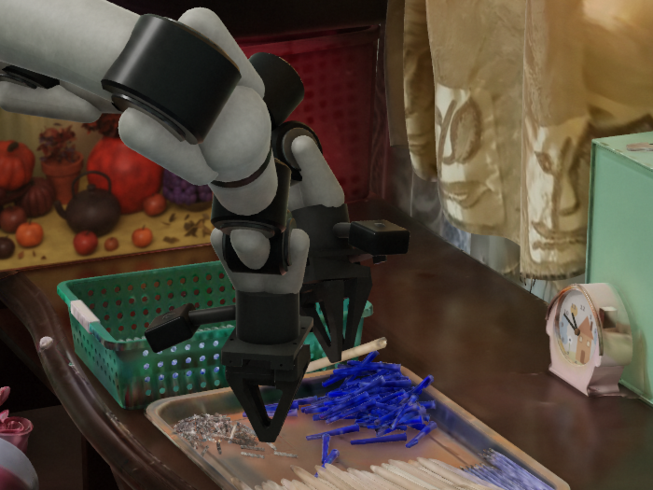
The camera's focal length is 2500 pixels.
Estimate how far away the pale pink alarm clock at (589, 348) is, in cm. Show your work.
Physical size: about 11.6 cm
Edges: (585, 283), (593, 395)
Apparent size = sqrt((593 - 585)^2 + (395 - 283)^2) = 112 px
Distance from the camera = focal length * physical size / apparent size = 2500 * 11.6 / 112 = 258.9 cm
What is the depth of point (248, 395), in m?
2.243
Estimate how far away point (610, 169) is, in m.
2.595
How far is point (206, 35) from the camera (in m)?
1.845
